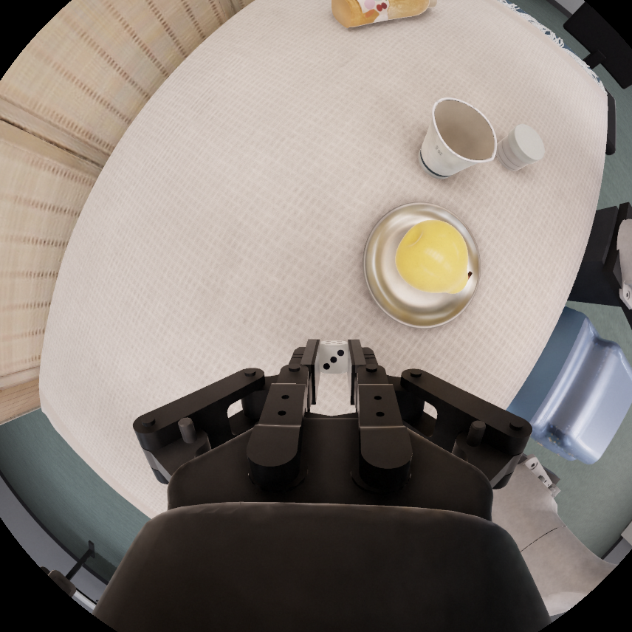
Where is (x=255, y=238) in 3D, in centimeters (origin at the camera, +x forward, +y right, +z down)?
(29.6, -7.0, -8.8)

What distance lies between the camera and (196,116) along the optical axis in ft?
0.911

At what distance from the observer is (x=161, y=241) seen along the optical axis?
0.303 meters

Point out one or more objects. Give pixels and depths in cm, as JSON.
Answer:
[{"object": "yellow pear", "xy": [425, 269], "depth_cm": 22.4}, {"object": "white cup", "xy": [450, 146], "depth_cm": 25.7}, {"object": "juice bottle", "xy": [402, 0], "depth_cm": 18.3}]

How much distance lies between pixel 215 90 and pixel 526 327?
545mm

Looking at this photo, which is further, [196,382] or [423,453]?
[196,382]

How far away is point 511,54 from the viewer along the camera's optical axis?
0.222 meters

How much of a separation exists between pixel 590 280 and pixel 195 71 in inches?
31.05

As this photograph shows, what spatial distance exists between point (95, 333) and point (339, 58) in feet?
1.788

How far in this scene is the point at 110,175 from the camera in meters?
0.295

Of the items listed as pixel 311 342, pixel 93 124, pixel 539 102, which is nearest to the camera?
pixel 311 342

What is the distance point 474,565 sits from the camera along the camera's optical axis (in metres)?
0.017

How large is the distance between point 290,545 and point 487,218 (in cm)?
36.3

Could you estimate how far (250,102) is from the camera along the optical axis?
0.272 metres

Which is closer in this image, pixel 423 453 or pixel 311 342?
pixel 423 453

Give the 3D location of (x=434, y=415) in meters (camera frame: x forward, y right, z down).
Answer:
(0.312, 0.151, 0.130)

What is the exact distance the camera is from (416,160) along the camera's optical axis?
0.272m

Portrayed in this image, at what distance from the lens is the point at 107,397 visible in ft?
1.125
